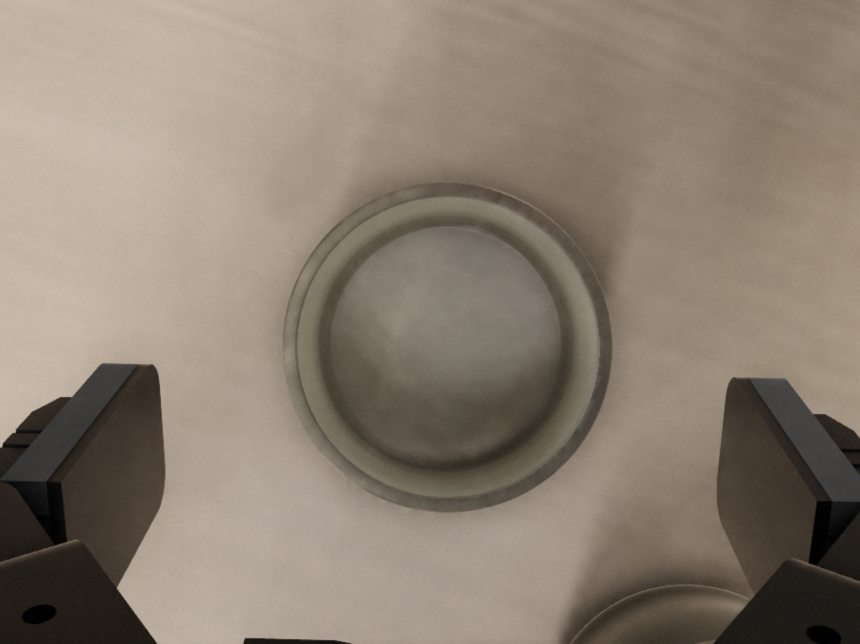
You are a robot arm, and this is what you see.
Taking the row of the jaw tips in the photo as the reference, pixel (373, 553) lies below it.
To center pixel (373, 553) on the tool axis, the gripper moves 1.4 cm left and 5.1 cm down.
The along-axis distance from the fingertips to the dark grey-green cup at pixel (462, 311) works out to 6.0 cm.
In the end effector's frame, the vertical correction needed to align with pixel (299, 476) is 3.7 cm down.
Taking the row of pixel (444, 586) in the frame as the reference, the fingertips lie above it.
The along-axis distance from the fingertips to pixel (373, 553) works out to 4.8 cm.
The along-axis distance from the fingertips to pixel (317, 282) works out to 3.8 cm.
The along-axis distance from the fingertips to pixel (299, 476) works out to 5.3 cm.
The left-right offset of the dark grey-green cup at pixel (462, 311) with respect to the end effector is 0.3 cm right.
